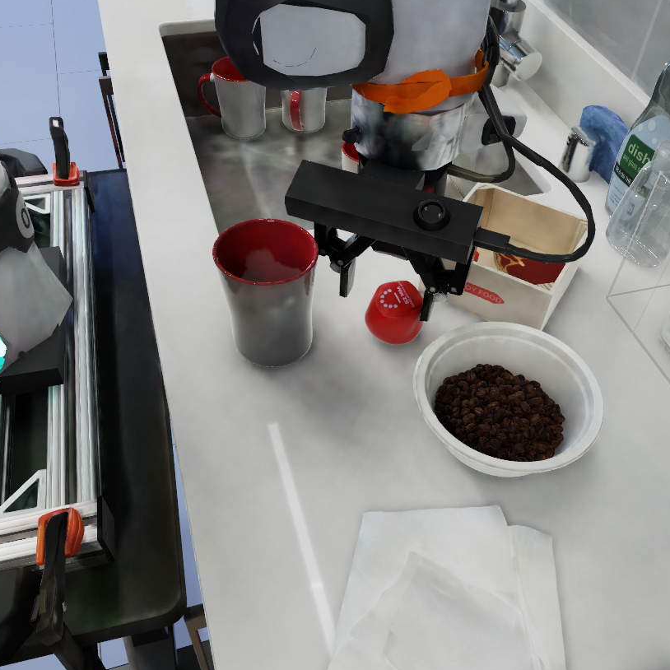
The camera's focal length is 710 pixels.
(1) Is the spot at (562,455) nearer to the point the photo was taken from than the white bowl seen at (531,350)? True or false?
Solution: True
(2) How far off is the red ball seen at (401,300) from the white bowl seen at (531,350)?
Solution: 0.126 m
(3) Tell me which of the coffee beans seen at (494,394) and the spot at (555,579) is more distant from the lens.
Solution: The coffee beans seen at (494,394)
